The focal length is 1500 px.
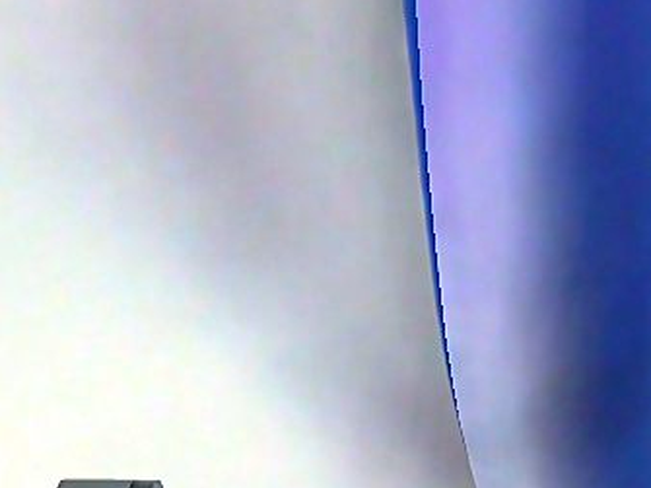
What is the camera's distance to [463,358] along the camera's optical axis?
0.383ft

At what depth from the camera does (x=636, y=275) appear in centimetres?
11.9

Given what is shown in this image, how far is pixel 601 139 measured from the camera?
0.352ft

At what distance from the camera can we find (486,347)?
0.116 m

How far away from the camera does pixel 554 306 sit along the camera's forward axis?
0.383 feet

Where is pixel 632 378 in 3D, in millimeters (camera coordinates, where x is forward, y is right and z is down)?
(128, 27, 12)

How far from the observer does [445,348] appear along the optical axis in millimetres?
118

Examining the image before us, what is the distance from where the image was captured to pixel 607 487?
0.453 feet

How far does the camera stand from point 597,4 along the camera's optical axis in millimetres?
99

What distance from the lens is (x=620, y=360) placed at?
126mm
